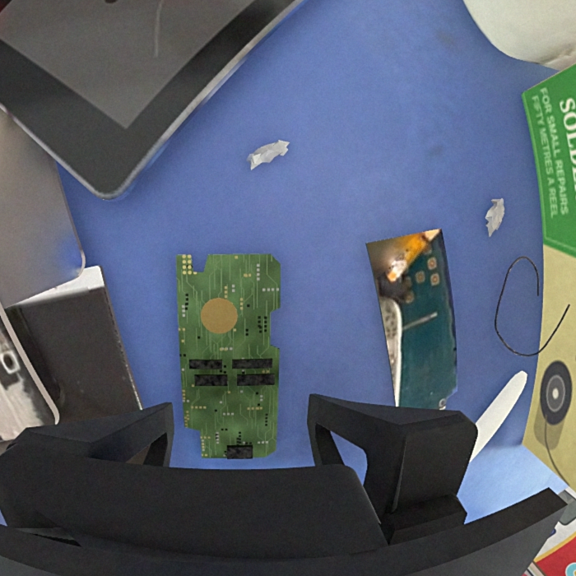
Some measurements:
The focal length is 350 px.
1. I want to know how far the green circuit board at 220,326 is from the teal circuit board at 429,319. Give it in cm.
9.6 cm.
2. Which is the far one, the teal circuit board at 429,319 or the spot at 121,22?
The teal circuit board at 429,319.
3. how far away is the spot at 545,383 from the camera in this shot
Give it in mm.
171 mm.
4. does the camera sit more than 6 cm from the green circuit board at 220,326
Yes.
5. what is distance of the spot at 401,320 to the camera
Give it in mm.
154 mm.
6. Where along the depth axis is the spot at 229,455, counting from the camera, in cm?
15.0 cm.
